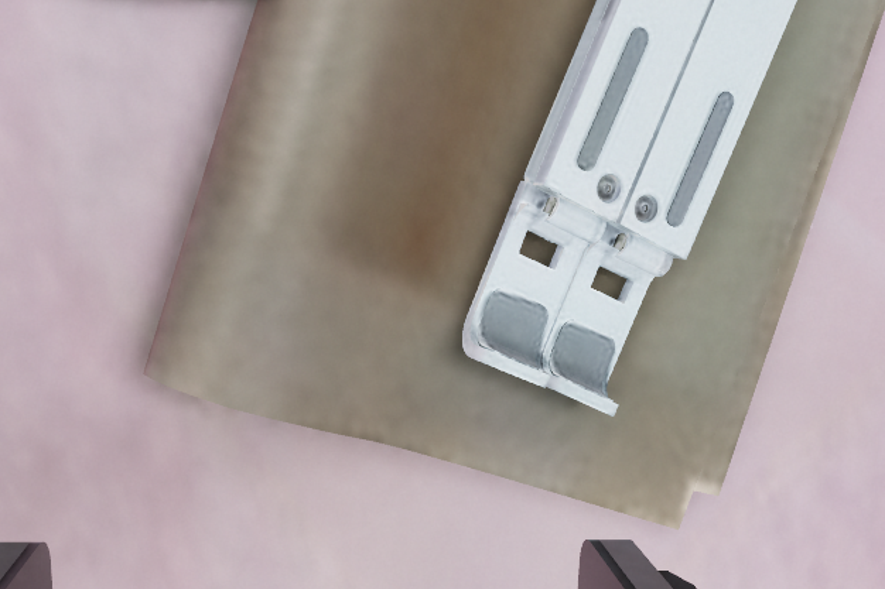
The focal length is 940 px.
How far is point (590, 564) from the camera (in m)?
0.14
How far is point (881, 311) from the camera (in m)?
0.37
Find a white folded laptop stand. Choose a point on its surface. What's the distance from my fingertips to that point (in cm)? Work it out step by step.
Where the fingertips would meet: at (318, 585), depth ≈ 15.2 cm
White folded laptop stand: at (636, 174), depth ≈ 29.9 cm
Forward = object depth - fingertip depth = 29.9 - 15.2 = 14.7 cm
Right of the fingertips ≈ 9.4 cm
Down from the fingertips ≈ -9.8 cm
Total distance = sqrt(forward^2 + right^2 + down^2) = sqrt(14.7^2 + 9.4^2 + (-9.8)^2) = 20.0 cm
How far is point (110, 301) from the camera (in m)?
0.27
